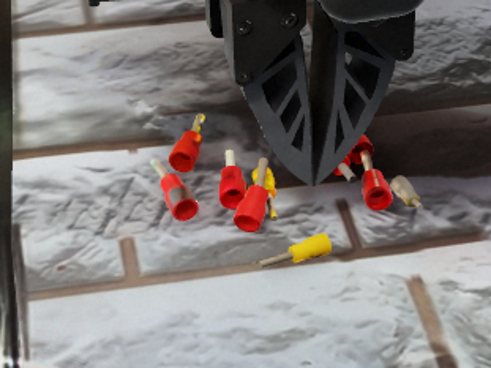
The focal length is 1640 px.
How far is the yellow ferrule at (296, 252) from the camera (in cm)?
62.1
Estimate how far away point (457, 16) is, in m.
0.751
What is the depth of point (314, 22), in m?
0.579
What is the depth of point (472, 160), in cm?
65.9
